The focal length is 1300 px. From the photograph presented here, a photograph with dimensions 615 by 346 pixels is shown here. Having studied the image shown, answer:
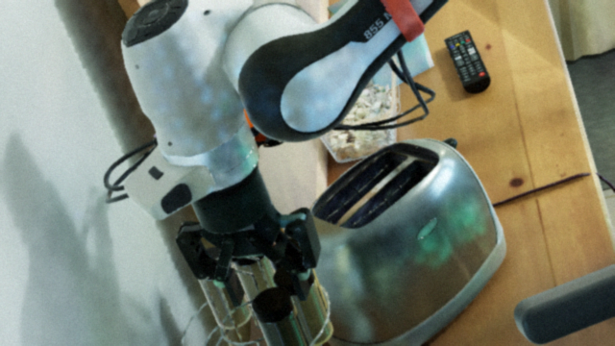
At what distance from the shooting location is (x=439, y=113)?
202.0cm

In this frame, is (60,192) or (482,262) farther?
(482,262)

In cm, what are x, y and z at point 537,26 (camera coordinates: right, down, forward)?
(37.6, -24.0, 213.3)

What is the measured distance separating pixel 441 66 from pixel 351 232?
66.3cm

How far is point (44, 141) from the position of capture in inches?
50.28

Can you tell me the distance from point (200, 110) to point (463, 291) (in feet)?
1.834

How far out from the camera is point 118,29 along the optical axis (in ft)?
5.215

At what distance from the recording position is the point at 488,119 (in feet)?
6.444

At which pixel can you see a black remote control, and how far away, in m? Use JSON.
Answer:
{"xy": [467, 74], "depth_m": 2.041}

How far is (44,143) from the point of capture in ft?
4.186

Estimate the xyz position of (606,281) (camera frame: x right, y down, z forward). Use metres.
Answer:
(0.220, 0.080, 0.960)

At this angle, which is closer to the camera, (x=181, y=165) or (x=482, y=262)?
(x=181, y=165)

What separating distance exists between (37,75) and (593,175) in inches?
32.21

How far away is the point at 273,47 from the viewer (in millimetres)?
1120

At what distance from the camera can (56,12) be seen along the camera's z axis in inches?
54.88

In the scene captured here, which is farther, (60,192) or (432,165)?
(432,165)

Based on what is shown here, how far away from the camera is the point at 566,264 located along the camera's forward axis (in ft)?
5.412

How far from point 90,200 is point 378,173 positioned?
434 mm
